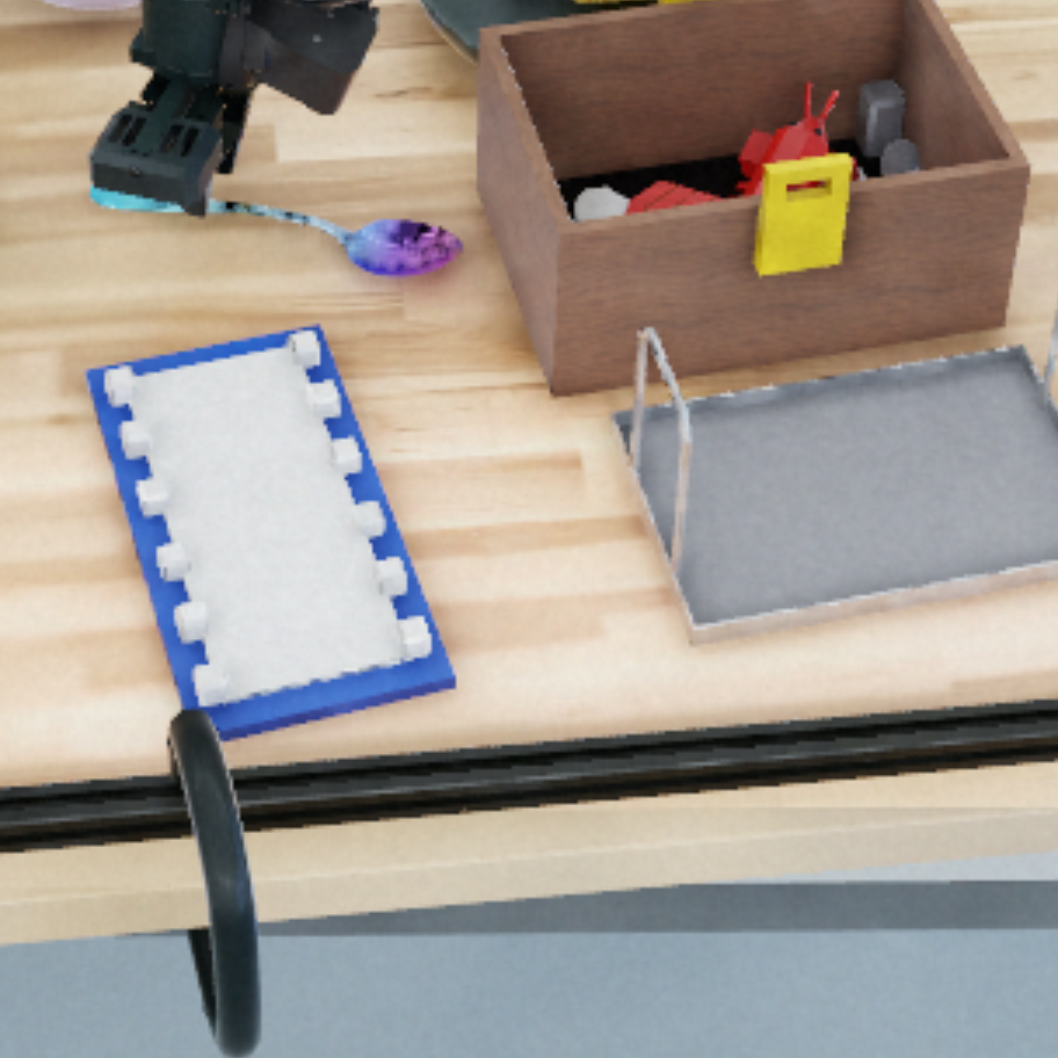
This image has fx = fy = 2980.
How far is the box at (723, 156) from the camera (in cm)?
148.7
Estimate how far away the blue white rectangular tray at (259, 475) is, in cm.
136.2
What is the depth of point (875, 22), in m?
1.54
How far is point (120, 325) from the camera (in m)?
1.46
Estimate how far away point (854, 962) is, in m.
1.50
